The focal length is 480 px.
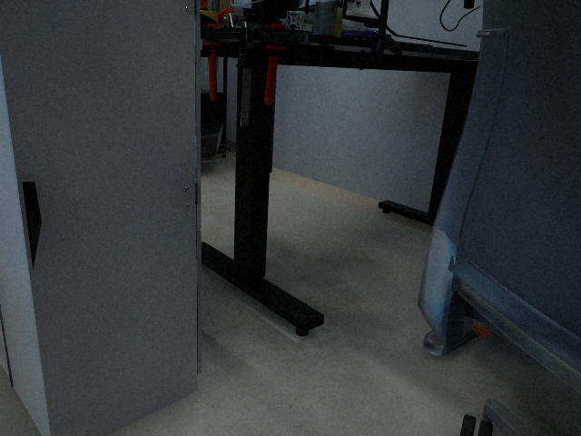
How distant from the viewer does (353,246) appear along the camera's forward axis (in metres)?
1.825

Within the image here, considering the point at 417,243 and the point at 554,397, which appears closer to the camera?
the point at 554,397

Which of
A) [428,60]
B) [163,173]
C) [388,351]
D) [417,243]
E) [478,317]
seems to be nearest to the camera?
[478,317]

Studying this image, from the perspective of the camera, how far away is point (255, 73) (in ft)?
3.911

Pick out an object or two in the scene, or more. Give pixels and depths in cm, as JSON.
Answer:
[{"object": "cabinet door", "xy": [198, 123], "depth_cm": 83.9}, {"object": "grey cylinder", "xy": [327, 10], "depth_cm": 94.2}]

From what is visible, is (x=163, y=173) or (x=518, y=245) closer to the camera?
(x=518, y=245)

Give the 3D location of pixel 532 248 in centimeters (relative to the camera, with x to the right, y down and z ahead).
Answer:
(19.5, 2.5, 39.1)

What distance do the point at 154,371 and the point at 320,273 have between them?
2.497 feet

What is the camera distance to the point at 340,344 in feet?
3.965

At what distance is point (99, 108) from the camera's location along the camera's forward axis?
2.344 feet

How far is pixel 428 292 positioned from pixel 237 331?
79.5cm

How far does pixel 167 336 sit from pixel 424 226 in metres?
1.433

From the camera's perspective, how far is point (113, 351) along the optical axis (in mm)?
846

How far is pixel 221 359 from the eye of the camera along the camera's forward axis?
112.4 cm

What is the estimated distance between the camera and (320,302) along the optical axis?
55.42 inches

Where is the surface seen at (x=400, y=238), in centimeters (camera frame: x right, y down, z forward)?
(44.0, 8.2, 193.6)

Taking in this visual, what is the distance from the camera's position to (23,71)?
0.633 metres

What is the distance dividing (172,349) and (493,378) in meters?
0.728
